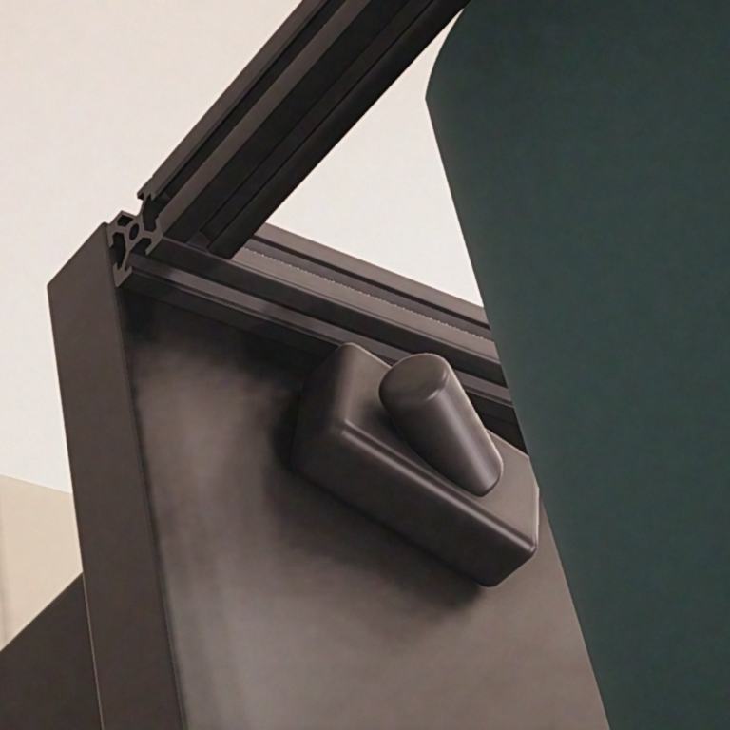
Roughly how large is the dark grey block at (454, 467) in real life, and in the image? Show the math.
Actual span ≈ 6.6 cm
Endpoints: (307, 377), (537, 518)
Apparent span = sqrt((537 - 307)^2 + (518 - 377)^2) = 270 px
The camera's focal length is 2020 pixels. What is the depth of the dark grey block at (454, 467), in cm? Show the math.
Depth = focal length * actual span / apparent span = 2020 * 6.6 / 270 = 49.4 cm
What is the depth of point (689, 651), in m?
0.354
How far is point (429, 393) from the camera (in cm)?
46.2
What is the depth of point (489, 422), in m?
0.542
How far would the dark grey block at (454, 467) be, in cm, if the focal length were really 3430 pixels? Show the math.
Depth = focal length * actual span / apparent span = 3430 * 6.6 / 270 = 83.8 cm
